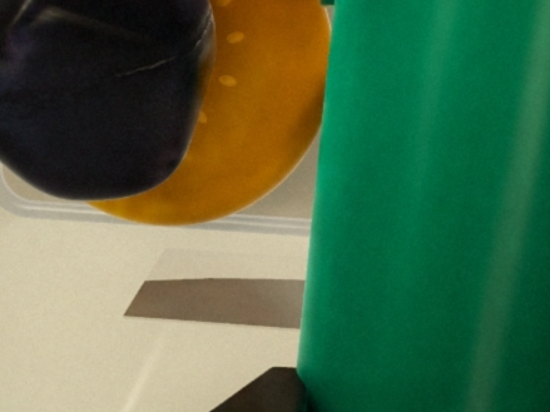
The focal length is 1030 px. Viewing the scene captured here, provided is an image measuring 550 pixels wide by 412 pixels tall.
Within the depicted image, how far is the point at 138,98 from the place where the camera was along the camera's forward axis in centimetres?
17.9

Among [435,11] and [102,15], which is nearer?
[435,11]

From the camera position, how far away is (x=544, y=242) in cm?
8.8

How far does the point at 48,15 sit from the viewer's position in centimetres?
16.5

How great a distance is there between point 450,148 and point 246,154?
0.13 metres

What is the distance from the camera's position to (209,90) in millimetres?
213

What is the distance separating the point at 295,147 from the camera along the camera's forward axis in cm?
22.4

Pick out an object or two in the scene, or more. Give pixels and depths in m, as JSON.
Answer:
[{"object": "green cylinder", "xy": [431, 272], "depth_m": 0.088}]

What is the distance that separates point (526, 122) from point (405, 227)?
14mm

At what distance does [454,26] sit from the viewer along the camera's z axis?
0.09 meters

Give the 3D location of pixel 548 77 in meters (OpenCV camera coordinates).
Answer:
(0.023, -0.011, 0.085)

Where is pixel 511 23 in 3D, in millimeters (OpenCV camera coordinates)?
(19, -15, 84)

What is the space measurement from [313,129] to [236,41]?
0.03 meters

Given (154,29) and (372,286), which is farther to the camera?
(154,29)

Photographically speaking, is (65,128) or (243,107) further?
(243,107)

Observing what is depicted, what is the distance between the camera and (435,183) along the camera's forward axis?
87 millimetres

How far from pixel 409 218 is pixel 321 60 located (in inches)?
5.38

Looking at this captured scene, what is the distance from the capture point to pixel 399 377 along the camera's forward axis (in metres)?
0.09
